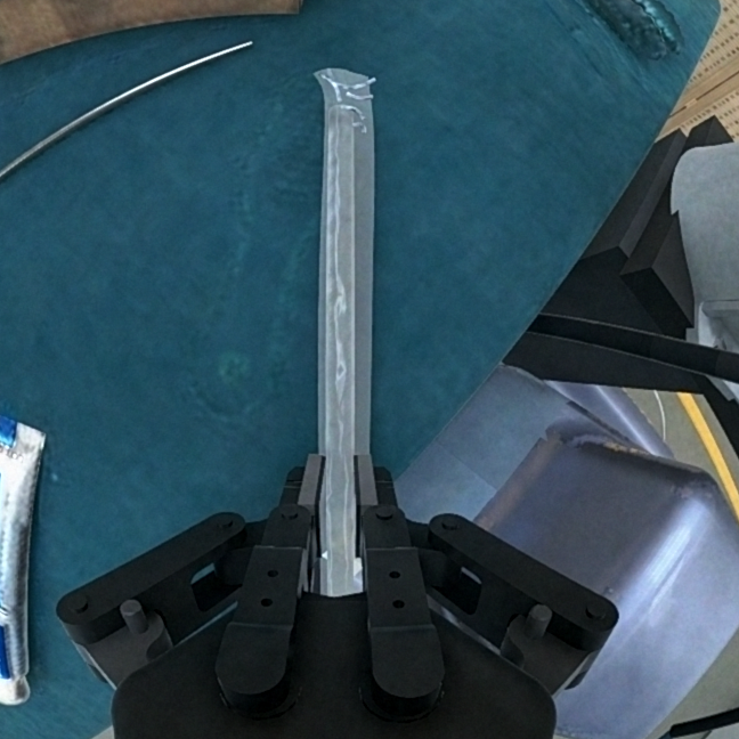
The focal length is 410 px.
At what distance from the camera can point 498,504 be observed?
1.153 feet

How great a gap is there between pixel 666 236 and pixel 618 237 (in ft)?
0.114

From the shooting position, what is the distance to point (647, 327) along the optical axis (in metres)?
0.238

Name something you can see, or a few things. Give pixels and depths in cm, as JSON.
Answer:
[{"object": "long thin strip", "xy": [344, 300], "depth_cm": 14.9}, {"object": "thin metal rod", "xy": [57, 136], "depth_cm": 15.1}]

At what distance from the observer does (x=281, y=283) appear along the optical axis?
175 millimetres

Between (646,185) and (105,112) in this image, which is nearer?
(105,112)

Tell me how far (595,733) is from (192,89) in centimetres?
48.0

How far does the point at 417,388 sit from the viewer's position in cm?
18.4

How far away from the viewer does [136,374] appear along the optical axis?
0.167m

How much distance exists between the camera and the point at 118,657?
6.2 cm

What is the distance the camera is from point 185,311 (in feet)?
0.557

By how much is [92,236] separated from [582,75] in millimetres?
303

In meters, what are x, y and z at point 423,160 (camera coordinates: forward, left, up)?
(0.182, -0.027, 0.101)

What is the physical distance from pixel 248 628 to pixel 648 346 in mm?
189

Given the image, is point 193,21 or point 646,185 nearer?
point 193,21

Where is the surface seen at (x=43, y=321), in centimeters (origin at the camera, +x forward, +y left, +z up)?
(15.9, 16.1, 2.2)

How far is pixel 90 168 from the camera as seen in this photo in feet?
0.523

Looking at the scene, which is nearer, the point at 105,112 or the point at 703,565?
the point at 105,112
